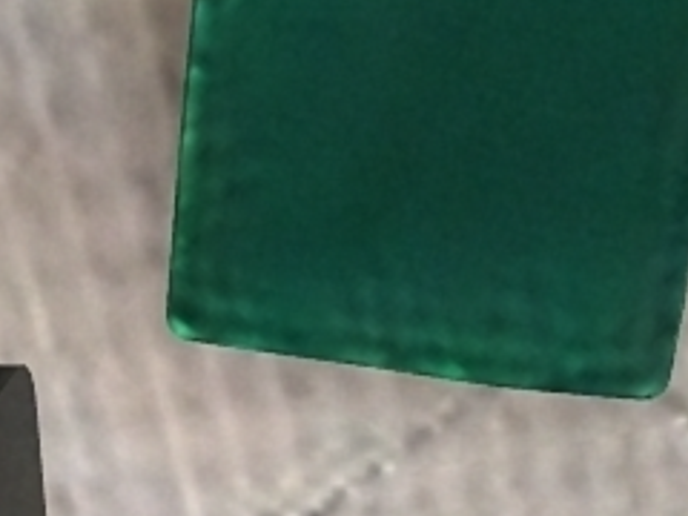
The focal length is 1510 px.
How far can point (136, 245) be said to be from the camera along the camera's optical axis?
224 mm

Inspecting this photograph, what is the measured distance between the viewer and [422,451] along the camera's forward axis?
232 millimetres

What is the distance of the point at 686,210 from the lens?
19.0cm

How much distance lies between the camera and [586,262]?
192 millimetres

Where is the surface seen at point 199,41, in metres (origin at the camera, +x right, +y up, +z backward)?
(-0.017, 0.026, -0.186)

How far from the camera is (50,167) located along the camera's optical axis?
0.727 feet

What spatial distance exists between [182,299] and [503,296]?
0.041 meters

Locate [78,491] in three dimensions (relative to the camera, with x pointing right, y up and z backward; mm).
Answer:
(-41, -37, -236)

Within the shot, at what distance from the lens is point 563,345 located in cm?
19.5

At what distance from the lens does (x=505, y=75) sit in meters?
0.186

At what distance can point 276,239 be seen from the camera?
0.633ft

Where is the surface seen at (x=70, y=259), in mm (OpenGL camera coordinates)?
(-40, 0, -225)

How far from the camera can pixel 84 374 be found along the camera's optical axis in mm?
230

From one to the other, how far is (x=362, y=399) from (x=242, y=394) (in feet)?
0.060
